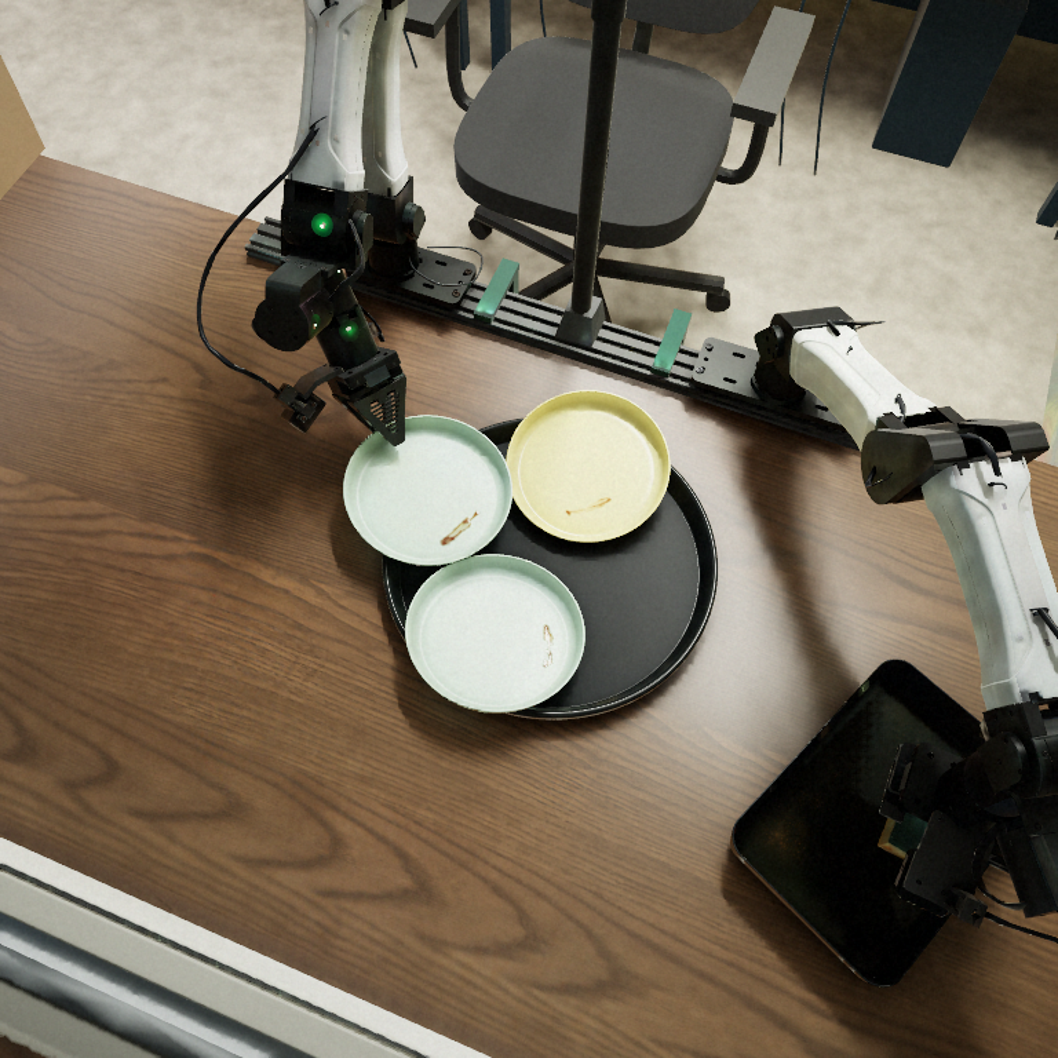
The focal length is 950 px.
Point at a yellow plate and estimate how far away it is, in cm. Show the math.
Pixel: (571, 444)
Opposite edges: (574, 391), (604, 541)
Span in the image = sqrt((604 - 574)^2 + (541 - 391)^2) = 153 px
Actual span: about 18.2 cm
Distance from the camera = focal length * actual span / span in the image = 950 * 18.2 / 153 = 113.0 cm
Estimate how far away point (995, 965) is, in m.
0.86
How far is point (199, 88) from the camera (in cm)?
251.6
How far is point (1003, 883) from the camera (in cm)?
89.5
